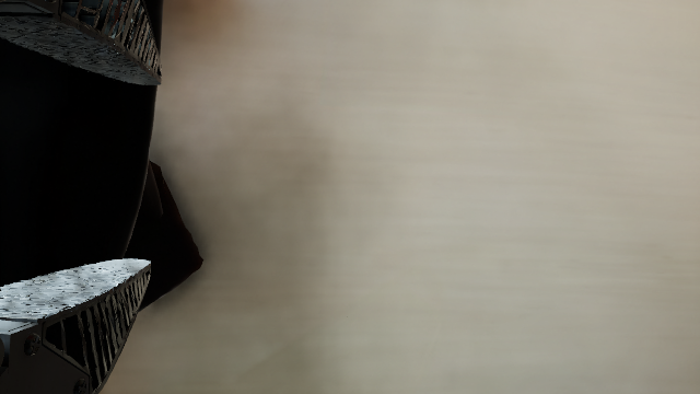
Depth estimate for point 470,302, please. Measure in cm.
35.1 cm
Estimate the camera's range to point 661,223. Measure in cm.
37.1 cm
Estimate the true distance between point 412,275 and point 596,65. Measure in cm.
16.9 cm
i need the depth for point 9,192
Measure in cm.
18.9 cm
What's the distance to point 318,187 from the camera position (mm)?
329 mm
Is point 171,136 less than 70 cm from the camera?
yes
